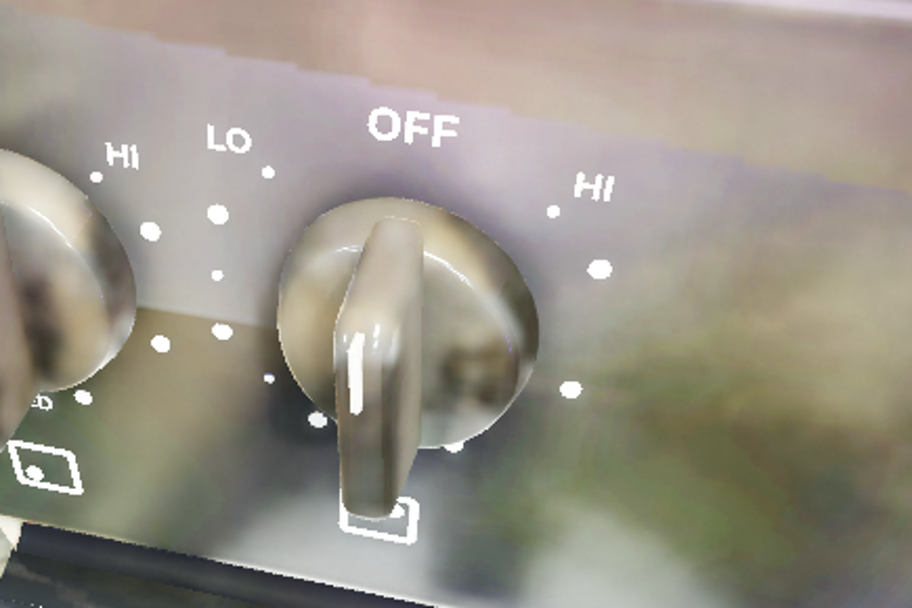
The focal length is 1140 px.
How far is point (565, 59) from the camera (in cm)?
15.5
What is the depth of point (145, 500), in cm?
24.1
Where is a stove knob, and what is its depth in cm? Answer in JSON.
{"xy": [363, 273], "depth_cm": 16.3}
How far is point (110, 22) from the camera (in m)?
0.169
